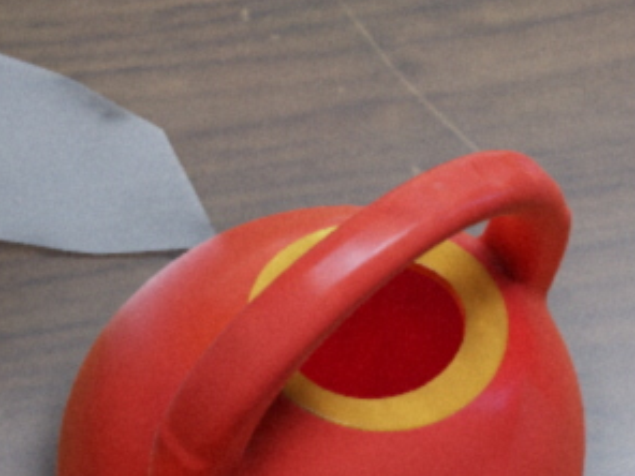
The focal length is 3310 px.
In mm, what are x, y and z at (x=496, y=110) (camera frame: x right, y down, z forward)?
(48, -34, 894)

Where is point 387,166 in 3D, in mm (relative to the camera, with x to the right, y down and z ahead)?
(19, -19, 885)

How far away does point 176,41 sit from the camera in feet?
2.942

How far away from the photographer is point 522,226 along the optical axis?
76.9cm

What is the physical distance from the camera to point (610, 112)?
0.896 meters

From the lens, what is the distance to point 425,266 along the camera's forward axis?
78.6cm

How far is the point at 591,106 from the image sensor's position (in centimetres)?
89.7

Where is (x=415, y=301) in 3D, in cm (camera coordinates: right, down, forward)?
(2.6, 1.7, 86.6)

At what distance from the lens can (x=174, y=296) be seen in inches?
30.55

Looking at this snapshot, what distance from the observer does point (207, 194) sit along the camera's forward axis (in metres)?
0.878

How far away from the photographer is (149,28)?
0.898 metres

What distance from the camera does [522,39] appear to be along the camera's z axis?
90.4cm
